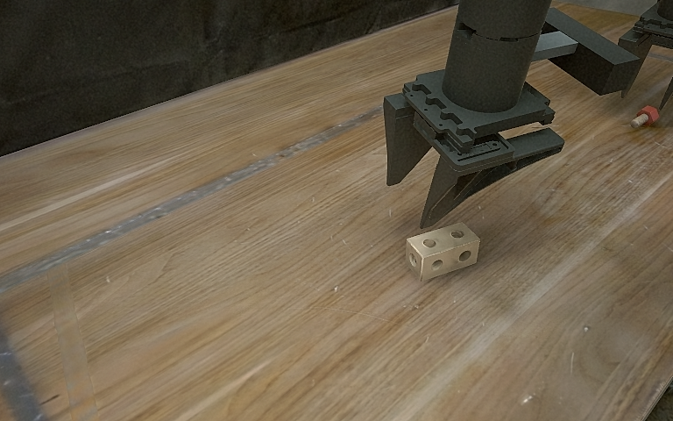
### How much extra distance from the camera does the red screw at x=643, y=115 have compared with the wooden block at x=425, y=257? A rough figure will do. Use a full sentence.
The difference in camera distance, the red screw at x=643, y=115 minus the wooden block at x=425, y=257, is 0.24 metres.

### How far does the camera sit from point x=152, y=330? A rough figure will do. Use a full sentence.
In camera coordinates, point x=152, y=330 has a depth of 0.44 metres.

### dist the red screw at x=643, y=115 to the wooden block at x=425, y=257? A rough figure will do. Use a full sentence.
The direct distance between the red screw at x=643, y=115 and the wooden block at x=425, y=257 works out to 0.44 metres.

### Tell me how far into the scene point x=551, y=303 sits, measured from the camera. A rough figure will do. Use a full sentence.
From the viewpoint of this photo, point x=551, y=303 is 0.45 metres away.

